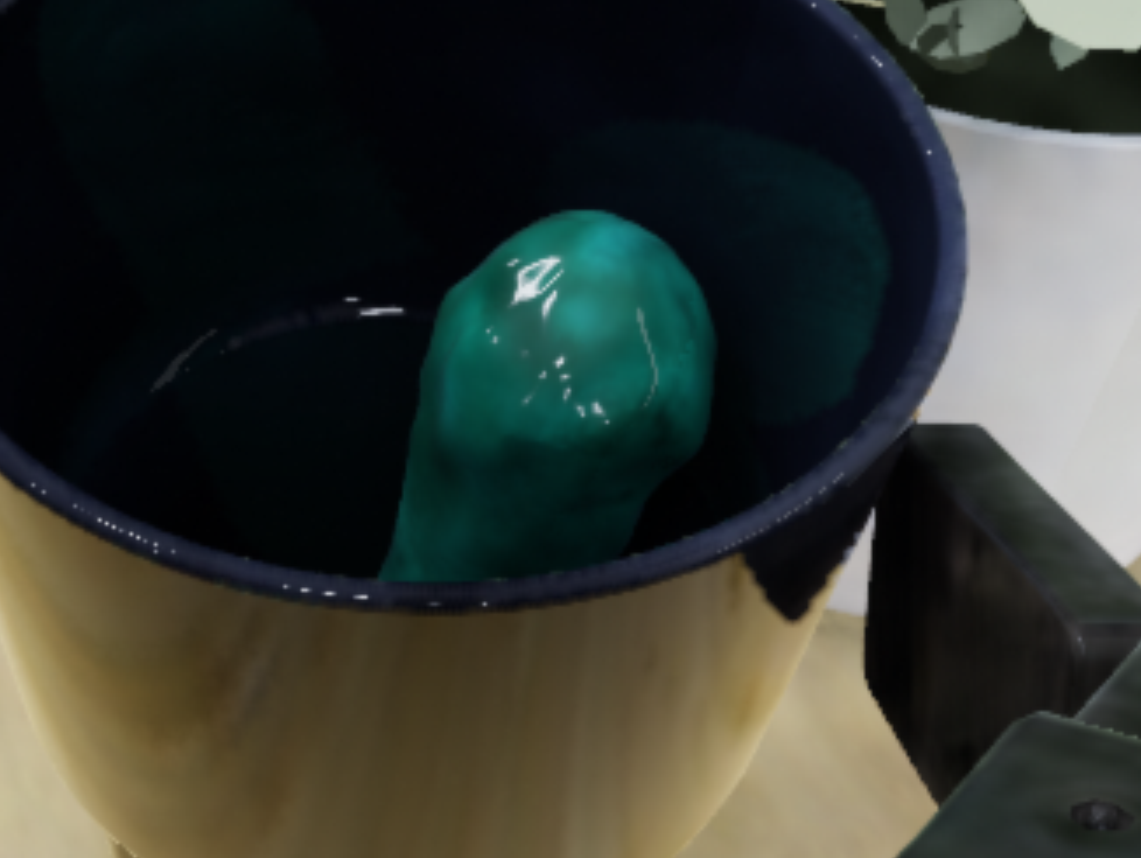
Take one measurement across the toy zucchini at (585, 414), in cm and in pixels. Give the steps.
Actual size ≈ 2.5 cm
Edges: (420, 380), (703, 439)
Apparent size = √((703 - 420)² + (439 - 380)²) = 289 px
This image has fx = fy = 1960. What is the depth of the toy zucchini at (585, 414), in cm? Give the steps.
Depth = focal length × actual size / apparent size = 1960 × 2.5 / 289 = 17.0 cm
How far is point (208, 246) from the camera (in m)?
0.19
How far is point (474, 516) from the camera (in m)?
0.17
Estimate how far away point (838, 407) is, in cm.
15.6
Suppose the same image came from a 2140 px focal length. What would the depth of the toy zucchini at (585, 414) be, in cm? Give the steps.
Depth = focal length × actual size / apparent size = 2140 × 2.5 / 289 = 18.5 cm
